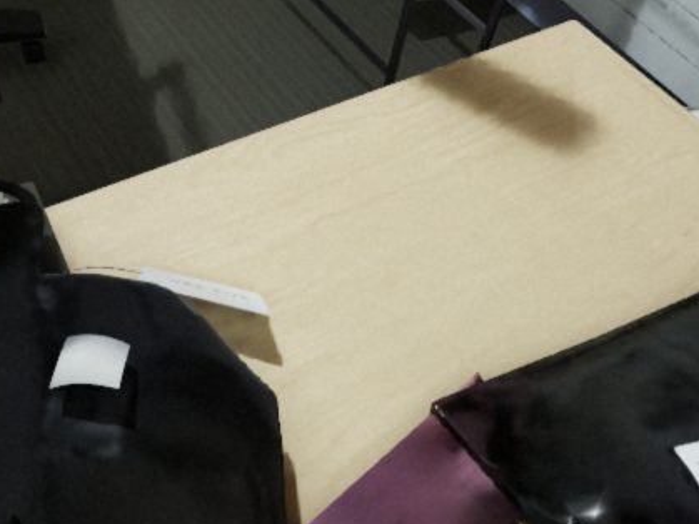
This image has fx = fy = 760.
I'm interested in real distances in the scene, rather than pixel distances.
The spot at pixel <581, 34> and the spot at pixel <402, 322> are 30.6 cm apart.
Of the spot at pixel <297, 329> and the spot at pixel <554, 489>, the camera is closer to the spot at pixel <554, 489>.
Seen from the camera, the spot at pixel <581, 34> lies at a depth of 57.6 cm.
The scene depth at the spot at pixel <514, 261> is 43.0 cm.
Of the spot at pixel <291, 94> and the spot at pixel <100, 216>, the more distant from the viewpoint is the spot at pixel <291, 94>.
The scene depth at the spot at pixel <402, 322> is 39.2 cm.
